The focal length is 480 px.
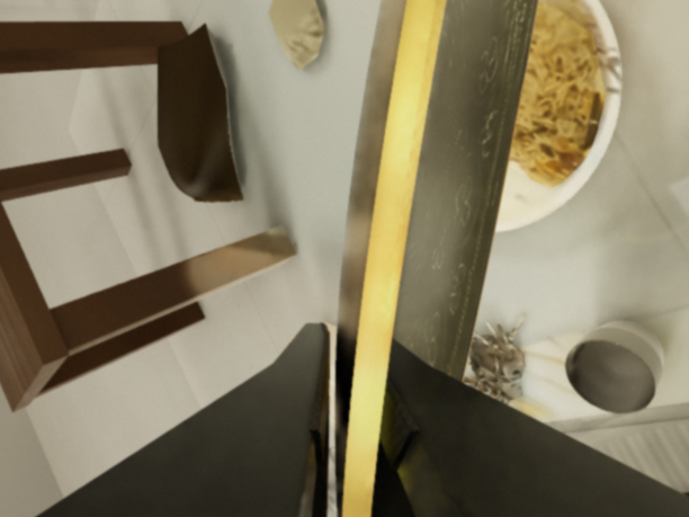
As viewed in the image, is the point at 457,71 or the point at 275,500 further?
the point at 457,71

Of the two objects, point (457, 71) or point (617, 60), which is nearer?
point (457, 71)

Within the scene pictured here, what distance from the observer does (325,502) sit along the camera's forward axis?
87mm

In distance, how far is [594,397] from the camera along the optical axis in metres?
0.417

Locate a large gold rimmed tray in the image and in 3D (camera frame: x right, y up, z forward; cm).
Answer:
(431, 250), at (4.8, 0.4, 26.6)

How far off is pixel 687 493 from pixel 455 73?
0.418 m

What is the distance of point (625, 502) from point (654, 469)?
0.504 m

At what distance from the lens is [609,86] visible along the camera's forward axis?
35.7 cm

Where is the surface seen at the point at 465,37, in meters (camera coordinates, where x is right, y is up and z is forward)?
(0.057, 0.105, 0.231)

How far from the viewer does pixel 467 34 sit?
234 millimetres

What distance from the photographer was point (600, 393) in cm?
42.2

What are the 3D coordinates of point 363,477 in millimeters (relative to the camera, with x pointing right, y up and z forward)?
(2, -29, 64)

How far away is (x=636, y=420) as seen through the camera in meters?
0.445

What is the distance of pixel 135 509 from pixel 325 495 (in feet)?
0.189

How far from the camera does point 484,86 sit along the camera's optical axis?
29.9 cm

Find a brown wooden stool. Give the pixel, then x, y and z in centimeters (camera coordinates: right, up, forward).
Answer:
(48,348), at (-29.7, -9.0, 46.9)

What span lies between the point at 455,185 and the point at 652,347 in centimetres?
22.8

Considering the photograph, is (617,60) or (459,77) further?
(617,60)

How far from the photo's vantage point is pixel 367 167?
64 mm
